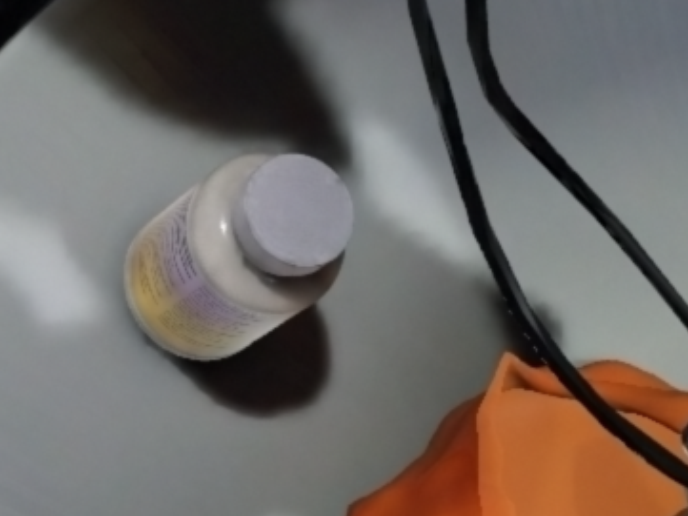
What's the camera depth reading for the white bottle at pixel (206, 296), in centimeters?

93.4cm

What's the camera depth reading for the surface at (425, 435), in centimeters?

102.1cm

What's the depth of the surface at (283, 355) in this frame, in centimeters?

100.6cm

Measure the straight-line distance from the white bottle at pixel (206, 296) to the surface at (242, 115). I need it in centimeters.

11.4cm

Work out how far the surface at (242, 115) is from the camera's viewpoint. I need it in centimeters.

102.6cm

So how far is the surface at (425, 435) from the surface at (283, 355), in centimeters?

6.2cm

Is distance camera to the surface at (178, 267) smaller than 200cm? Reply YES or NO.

YES

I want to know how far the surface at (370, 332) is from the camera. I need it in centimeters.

102.3cm

